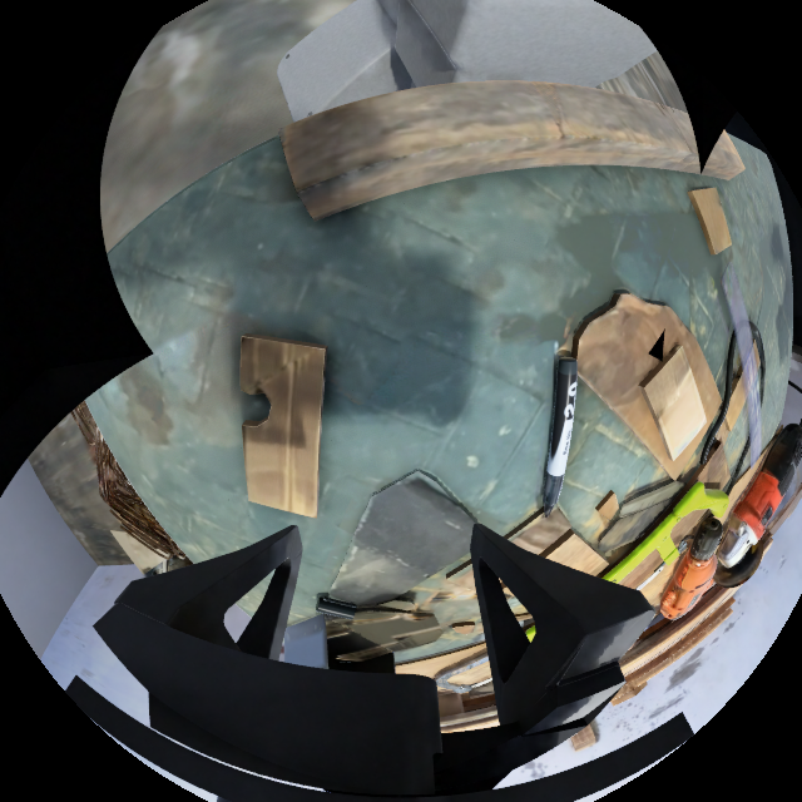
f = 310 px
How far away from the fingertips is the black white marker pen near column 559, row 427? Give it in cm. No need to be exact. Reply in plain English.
The gap from the gripper tips to the black white marker pen near column 559, row 427 is around 12 centimeters.

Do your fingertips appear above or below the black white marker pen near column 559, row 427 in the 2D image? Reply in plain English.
The fingertips appear below the black white marker pen near column 559, row 427 in the 2D image.

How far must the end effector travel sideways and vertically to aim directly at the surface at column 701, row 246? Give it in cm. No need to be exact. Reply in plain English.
Lining the jaws up with the surface at column 701, row 246 requires a translation of 25 centimeters to the right and 17 centimeters up.

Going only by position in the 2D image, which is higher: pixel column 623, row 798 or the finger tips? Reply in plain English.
In the 2D image, the finger tips appear higher than pixel column 623, row 798.

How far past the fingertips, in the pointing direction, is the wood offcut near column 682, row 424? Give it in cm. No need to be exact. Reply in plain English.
In the gripper's forward direction, the gap from the tips to the wood offcut near column 682, row 424 measures 6 centimeters.

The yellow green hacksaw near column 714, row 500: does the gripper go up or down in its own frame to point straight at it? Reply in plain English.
In the tool frame, pointing straight at the yellow green hacksaw near column 714, row 500 requires the gripper to move down.

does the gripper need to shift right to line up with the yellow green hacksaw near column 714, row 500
yes

